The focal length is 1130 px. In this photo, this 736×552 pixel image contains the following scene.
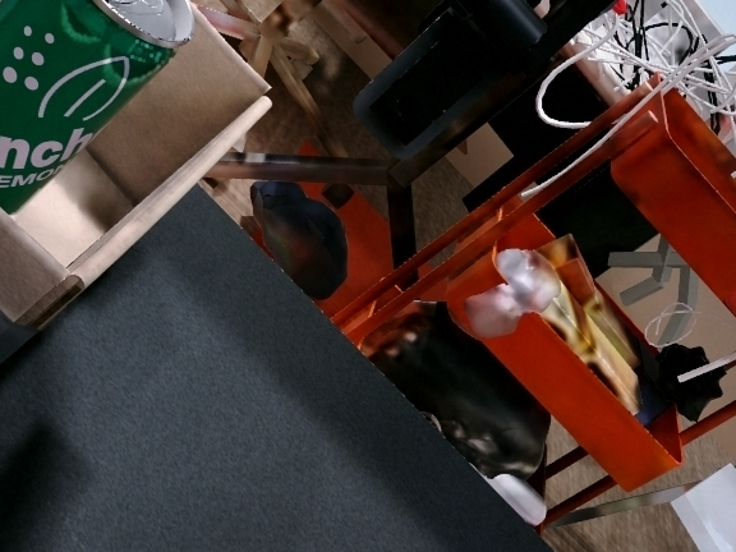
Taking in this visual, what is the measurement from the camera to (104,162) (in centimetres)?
50.4

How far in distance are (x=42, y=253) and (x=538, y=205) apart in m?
1.161

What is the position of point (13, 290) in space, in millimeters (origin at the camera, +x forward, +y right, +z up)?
(317, -99, -4)

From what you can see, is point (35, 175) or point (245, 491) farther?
point (245, 491)

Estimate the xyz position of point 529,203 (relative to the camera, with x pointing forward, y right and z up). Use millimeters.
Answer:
(1433, 204, 91)

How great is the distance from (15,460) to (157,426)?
75 millimetres

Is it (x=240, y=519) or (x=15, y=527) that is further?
(x=240, y=519)

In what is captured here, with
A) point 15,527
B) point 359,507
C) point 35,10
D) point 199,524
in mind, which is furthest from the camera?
point 359,507

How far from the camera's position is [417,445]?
598mm

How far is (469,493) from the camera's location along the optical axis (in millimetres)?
610

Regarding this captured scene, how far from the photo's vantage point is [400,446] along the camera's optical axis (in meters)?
0.585

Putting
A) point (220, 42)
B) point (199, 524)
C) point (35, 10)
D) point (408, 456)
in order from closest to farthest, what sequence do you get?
point (35, 10) → point (199, 524) → point (220, 42) → point (408, 456)

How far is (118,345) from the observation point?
18.31 inches

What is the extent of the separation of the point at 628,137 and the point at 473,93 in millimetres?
1122

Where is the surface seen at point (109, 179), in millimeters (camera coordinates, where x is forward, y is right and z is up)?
(507, -116, 43)

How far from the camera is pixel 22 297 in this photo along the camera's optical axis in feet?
1.040

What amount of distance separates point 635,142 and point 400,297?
1.217 feet

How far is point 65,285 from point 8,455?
98 millimetres

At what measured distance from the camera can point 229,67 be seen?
0.471 meters

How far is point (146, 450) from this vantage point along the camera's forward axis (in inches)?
17.36

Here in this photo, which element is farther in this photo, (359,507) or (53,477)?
(359,507)

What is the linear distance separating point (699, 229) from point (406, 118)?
1121 millimetres

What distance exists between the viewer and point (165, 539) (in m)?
0.420
